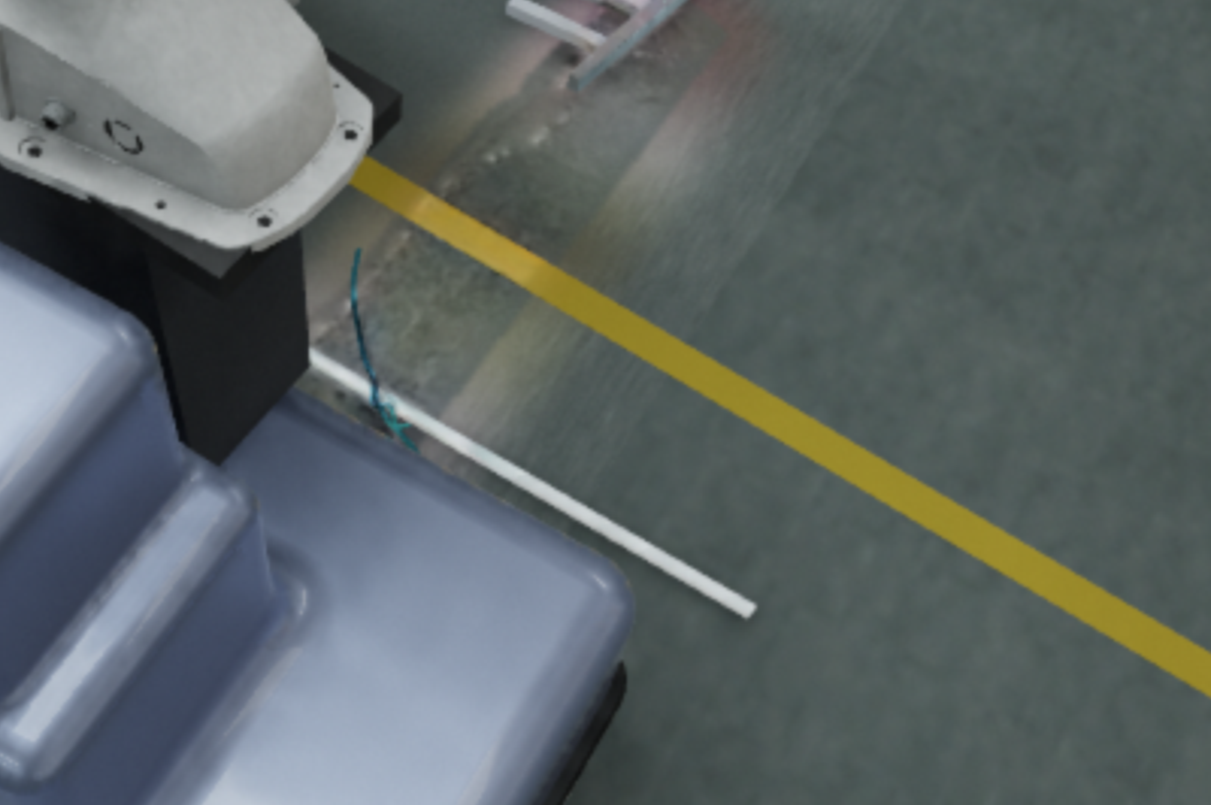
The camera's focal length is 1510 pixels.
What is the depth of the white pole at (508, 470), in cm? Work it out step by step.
Actual span ≈ 45.7 cm
Endpoints: (378, 395), (750, 611)
Apparent span = √((750 − 378)² + (611 − 395)²) = 430 px
Distance = focal length × actual span ÷ apparent span = 1510 × 45.7 ÷ 430 = 160.5 cm
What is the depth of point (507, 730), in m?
1.118
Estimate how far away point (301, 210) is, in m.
0.853
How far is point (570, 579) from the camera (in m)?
1.177
